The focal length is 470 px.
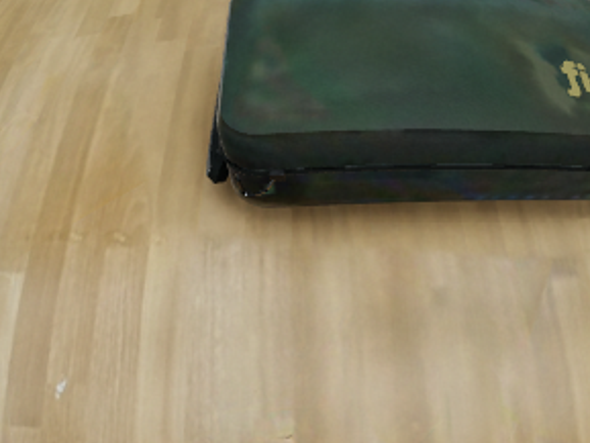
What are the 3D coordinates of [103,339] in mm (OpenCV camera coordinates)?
(-102, 61, 231)

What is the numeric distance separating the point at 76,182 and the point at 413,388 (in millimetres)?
236

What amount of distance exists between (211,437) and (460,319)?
5.42 inches

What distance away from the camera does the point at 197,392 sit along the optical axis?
0.710 feet

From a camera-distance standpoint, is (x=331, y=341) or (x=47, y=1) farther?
(x=47, y=1)

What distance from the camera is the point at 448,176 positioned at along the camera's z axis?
0.773 feet

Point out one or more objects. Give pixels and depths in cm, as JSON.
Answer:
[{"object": "dark green case", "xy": [552, 80], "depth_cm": 22.0}]

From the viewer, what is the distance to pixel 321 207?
26.6 centimetres

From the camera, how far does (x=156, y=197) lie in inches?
10.82

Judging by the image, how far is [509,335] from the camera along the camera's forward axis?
224 millimetres

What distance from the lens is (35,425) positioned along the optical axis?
8.18 inches

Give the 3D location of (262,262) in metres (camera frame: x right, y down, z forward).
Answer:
(-0.017, 0.022, 0.250)

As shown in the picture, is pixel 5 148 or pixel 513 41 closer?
pixel 513 41

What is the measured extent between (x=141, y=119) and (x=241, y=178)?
11.5 cm

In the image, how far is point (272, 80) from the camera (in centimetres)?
22.2

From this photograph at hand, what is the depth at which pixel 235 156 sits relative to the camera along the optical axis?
22.3cm

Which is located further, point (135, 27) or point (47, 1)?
point (47, 1)

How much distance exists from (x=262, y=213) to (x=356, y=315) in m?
0.078
